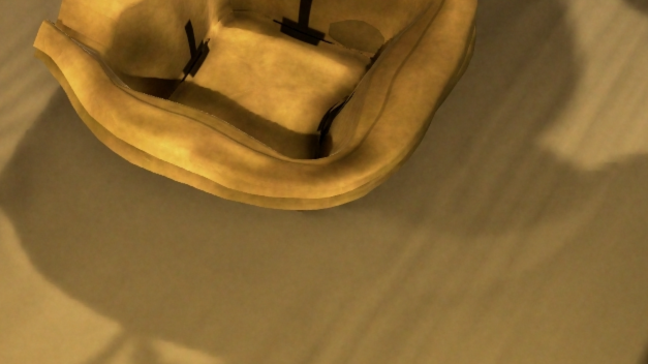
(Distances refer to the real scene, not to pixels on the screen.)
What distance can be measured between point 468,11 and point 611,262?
8.4 centimetres

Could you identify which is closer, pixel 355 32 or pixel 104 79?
pixel 104 79

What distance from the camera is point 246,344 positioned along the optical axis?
70.6cm

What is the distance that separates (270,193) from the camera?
2.236 ft

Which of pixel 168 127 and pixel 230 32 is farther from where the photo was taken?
pixel 230 32

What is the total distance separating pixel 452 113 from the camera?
75.7 cm

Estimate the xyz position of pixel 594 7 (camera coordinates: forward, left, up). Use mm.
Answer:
(784, -85, 55)

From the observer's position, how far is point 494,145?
2.464 feet

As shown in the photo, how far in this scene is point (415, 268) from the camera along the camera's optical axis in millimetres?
724

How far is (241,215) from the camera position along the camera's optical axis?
0.731 metres

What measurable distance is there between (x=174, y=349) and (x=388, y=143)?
0.084 meters

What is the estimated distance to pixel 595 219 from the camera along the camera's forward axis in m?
0.737

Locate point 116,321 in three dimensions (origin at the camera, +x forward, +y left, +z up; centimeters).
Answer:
(70.8, 5.9, -3.9)

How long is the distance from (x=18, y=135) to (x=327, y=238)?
0.098 metres

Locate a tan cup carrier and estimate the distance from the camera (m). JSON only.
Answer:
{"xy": [110, 47], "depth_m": 0.718}

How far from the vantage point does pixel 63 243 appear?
72.2 cm
